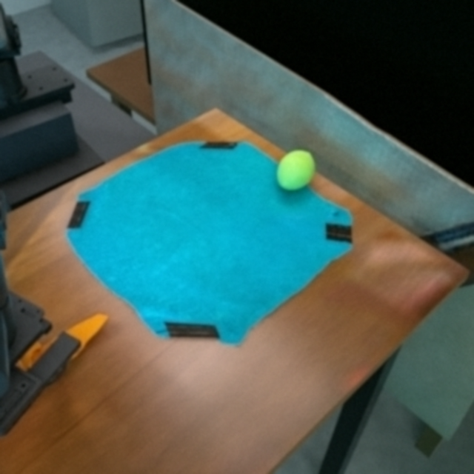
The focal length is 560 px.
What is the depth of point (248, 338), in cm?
61.2
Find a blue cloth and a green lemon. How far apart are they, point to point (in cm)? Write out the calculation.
Blue cloth: at (161, 207), depth: about 74.4 cm
Green lemon: at (300, 170), depth: about 74.2 cm
Offset across the image: about 19.1 cm
Depth offset = 74.4 - 74.2 = 0.2 cm
Distance = sqrt(offset across the image^2 + depth offset^2) = sqrt(19.1^2 + 0.2^2) = 19.1 cm
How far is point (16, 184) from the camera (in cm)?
83.1
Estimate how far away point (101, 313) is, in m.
0.63
